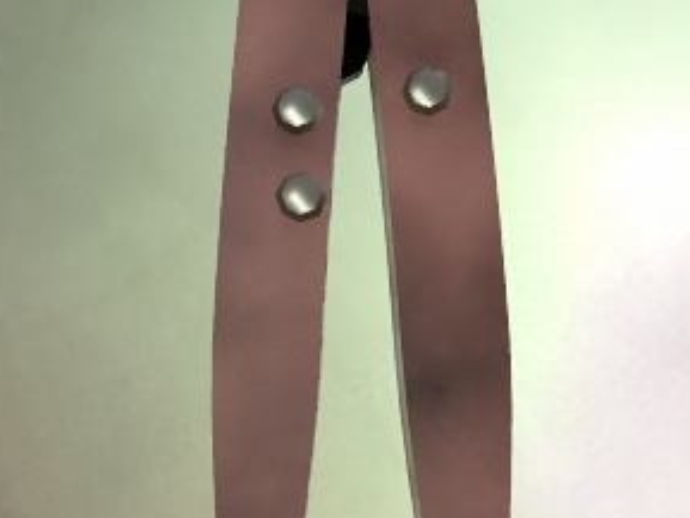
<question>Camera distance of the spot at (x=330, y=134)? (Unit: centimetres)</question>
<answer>9.8 cm</answer>
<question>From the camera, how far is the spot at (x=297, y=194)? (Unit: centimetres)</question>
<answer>9.6 cm</answer>
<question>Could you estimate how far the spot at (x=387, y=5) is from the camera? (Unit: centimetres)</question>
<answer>9.8 cm</answer>
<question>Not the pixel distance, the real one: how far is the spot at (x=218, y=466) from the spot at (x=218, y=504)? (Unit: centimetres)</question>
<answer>0.2 cm</answer>
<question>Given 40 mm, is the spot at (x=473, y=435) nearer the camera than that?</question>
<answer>No</answer>
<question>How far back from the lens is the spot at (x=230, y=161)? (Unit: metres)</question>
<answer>0.098 m</answer>
